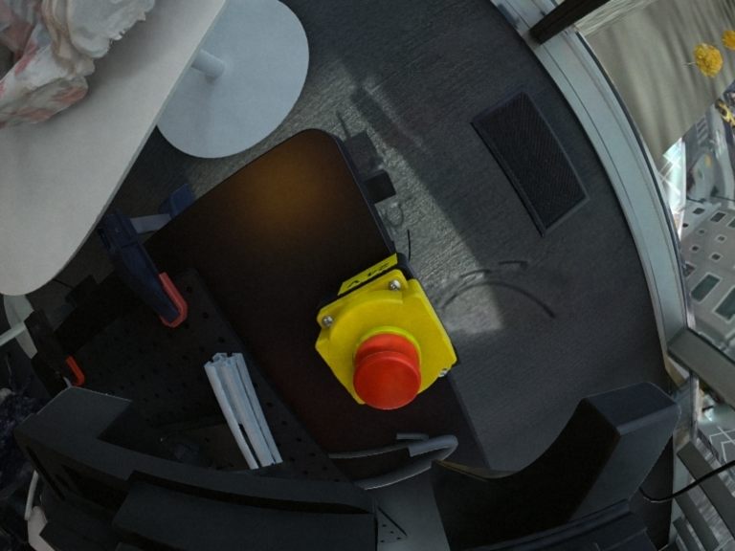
sideways alignment to the emergency stop button seen at (369, 315)	0.5cm right
gripper approach distance the emergency stop button seen at (369, 315)	6.5cm
claw alignment to the point at (159, 10)	17.2cm left, then 29.6cm up
L/R of the point at (122, 370) w.r.t. gripper	left
the point at (159, 10) depth along approach from fingertips	12.3cm
required lateral move for the point at (308, 263)	left
Vertical direction from the gripper's centerline to the emergency stop button seen at (369, 315) in wrist view	up
Image-frame vertical shift to point the jaws at the point at (308, 263)	up
